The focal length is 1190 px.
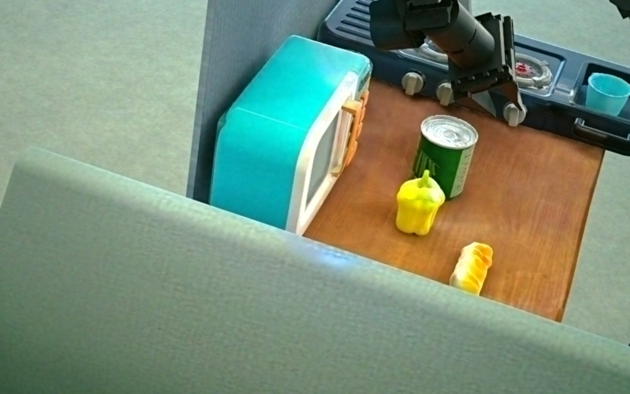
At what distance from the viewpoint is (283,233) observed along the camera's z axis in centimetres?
113.3

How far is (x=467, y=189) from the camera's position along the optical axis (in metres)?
1.464

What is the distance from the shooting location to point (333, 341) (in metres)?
1.151

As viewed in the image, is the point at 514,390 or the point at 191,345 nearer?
the point at 514,390

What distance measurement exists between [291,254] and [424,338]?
0.147 meters

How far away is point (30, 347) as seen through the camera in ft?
4.267

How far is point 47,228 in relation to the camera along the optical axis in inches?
47.08

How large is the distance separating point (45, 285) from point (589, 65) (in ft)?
2.806

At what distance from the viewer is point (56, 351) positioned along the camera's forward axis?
1.290 metres

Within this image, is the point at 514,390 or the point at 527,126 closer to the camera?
the point at 514,390

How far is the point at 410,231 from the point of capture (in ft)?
4.488

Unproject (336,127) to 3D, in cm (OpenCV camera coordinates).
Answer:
(2.4, -7.9, 134.4)

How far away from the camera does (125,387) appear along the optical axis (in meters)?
1.285

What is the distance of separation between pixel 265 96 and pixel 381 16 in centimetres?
26.9

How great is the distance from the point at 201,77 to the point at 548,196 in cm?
49.6

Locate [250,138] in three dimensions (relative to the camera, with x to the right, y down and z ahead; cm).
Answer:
(-6.8, -6.1, 124.2)

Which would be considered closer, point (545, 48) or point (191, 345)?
point (191, 345)
